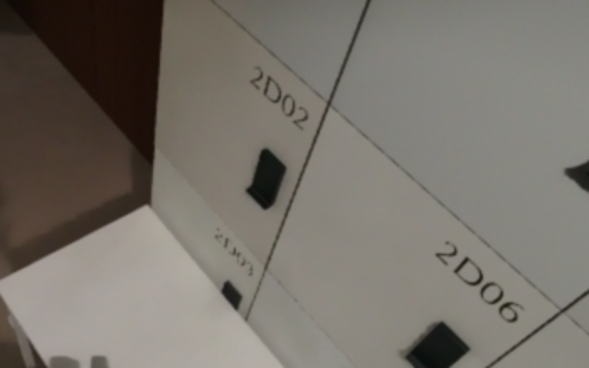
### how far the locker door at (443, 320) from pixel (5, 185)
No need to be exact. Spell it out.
one hundred ninety-six centimetres

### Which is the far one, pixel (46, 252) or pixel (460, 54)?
pixel (46, 252)

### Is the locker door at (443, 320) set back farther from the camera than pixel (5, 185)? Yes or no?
no

